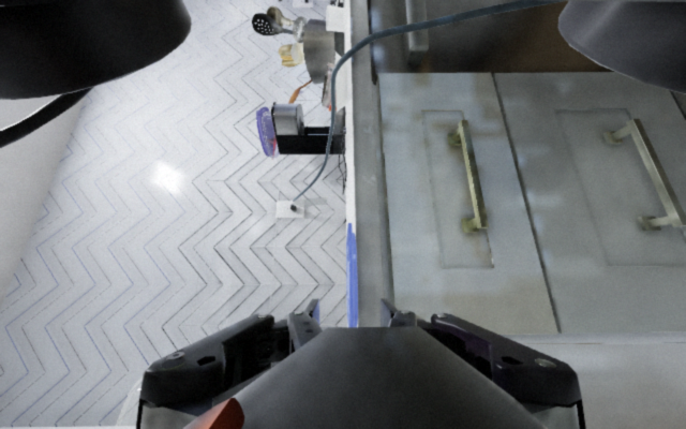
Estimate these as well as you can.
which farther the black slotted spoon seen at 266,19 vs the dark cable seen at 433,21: the black slotted spoon
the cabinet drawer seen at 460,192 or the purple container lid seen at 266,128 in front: the cabinet drawer
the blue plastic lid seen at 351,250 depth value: 22.6 centimetres
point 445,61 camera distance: 35.8 centimetres
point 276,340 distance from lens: 11.0 centimetres
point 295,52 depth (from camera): 88.1 centimetres
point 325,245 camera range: 89.0 centimetres
